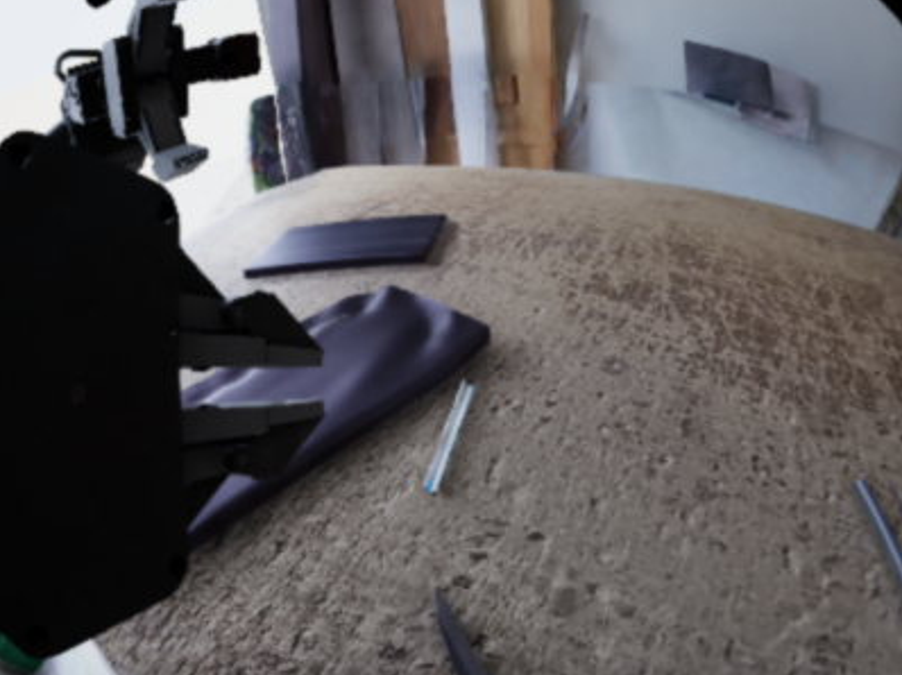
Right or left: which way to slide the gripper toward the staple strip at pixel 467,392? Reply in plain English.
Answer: I'd say right.
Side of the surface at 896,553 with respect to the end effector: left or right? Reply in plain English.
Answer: I'd say right.
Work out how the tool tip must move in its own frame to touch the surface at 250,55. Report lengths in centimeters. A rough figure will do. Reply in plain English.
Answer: 15 cm to the left, 30 cm up and 12 cm forward, gripper frame.
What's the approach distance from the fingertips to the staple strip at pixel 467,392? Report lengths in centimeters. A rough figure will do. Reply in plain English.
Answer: I'd say 26 cm.
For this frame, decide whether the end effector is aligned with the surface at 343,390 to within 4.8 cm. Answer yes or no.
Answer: no
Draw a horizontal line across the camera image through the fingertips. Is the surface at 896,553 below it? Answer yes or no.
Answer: Yes.
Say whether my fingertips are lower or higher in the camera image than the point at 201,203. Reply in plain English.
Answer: The fingertips are lower in the camera image.
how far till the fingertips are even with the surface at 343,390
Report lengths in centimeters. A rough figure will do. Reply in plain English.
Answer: The surface at 343,390 is 23 cm ahead.
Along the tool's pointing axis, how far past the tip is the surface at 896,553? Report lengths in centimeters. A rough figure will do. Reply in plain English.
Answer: Looks like 11 cm.
